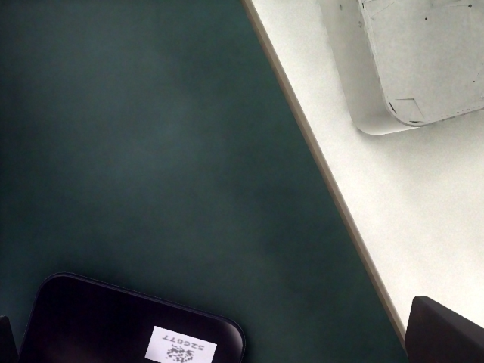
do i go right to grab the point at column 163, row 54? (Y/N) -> N
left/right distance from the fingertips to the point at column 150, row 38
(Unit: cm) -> 2.3 cm to the left
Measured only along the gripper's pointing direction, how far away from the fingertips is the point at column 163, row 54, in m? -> 0.099 m
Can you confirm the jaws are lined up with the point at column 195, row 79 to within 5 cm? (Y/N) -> Y
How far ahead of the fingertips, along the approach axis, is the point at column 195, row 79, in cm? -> 9.5 cm
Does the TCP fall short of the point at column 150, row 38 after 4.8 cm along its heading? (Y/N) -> Y
